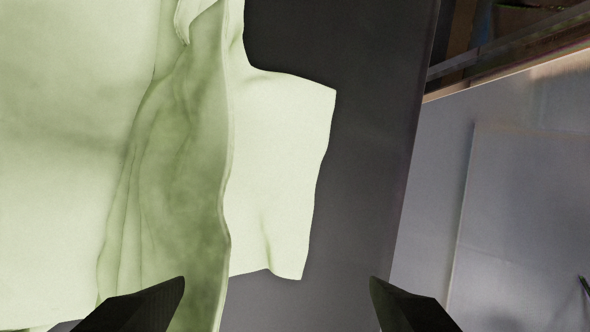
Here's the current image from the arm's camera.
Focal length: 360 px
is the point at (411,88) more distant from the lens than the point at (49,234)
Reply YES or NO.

YES

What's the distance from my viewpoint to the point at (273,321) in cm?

approx. 29.5 centimeters

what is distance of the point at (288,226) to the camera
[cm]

approx. 30.0 centimeters

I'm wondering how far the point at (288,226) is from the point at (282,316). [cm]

approx. 7.4 centimeters

